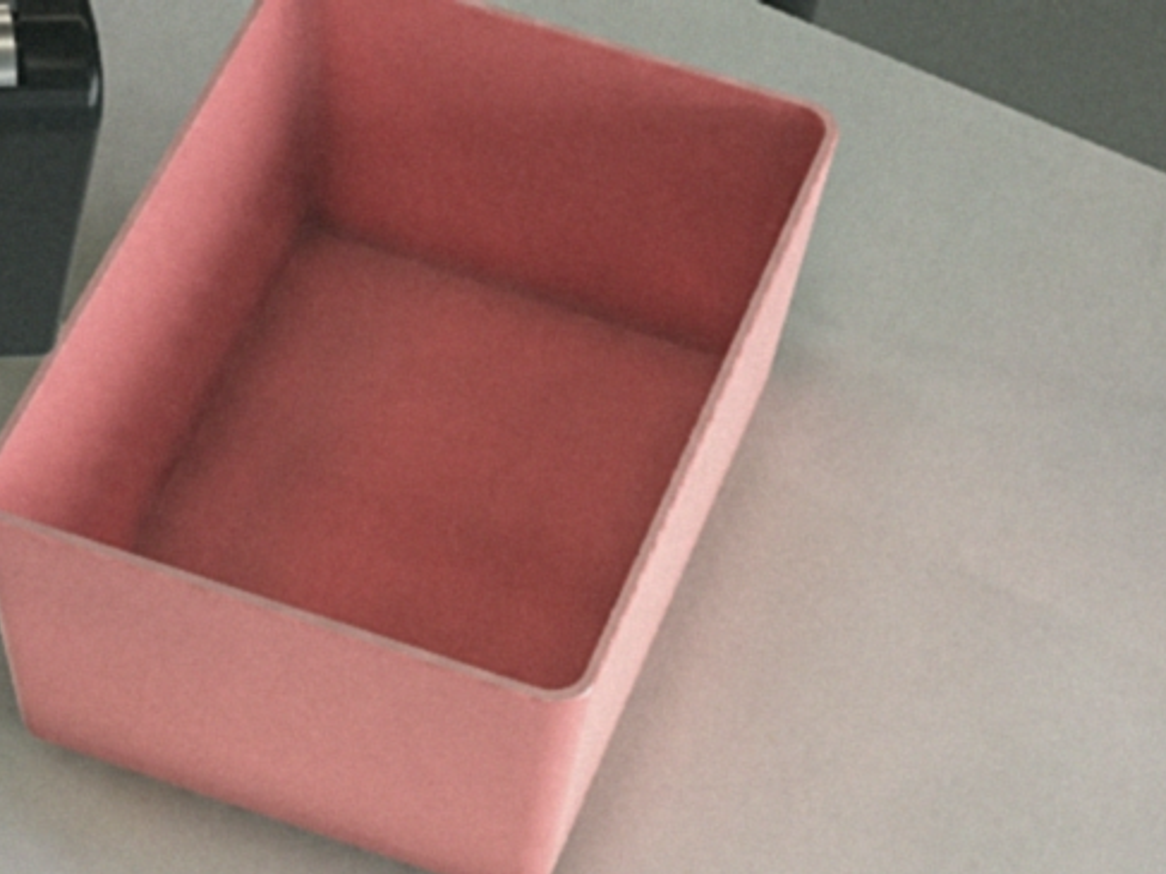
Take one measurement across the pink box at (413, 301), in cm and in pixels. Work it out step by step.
True span: about 15.1 cm
Edge pixels: (241, 806), (512, 11)
Apparent span = sqrt((512 - 241)^2 + (806 - 11)^2) = 840 px
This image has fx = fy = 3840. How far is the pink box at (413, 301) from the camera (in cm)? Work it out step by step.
Depth = focal length * true span / apparent span = 3840 * 15.1 / 840 = 69.0 cm
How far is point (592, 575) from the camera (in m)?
0.685
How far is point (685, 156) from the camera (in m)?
0.684
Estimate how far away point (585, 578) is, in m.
0.685
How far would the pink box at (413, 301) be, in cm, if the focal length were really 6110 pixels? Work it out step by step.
Depth = focal length * true span / apparent span = 6110 * 15.1 / 840 = 109.8 cm
